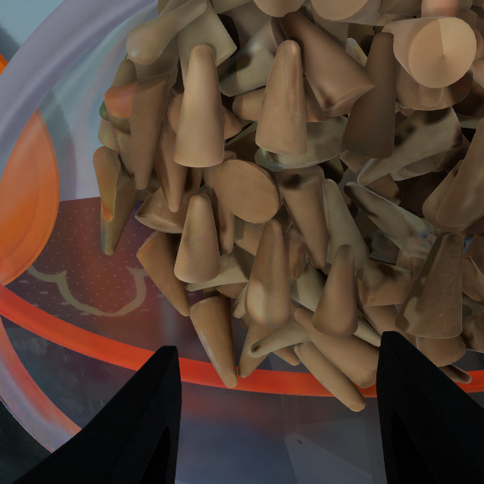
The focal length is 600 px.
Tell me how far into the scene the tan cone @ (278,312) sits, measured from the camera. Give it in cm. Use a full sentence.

The range from the camera to the tan cone @ (278,312) is 23.0 centimetres.

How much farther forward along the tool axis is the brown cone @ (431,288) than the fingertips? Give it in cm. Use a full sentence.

Projected onto the approach axis, the distance from the fingertips to the brown cone @ (431,288) comes to 8.0 centimetres.

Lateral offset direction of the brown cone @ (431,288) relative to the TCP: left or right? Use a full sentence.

In this image, the brown cone @ (431,288) sits on the gripper's right.

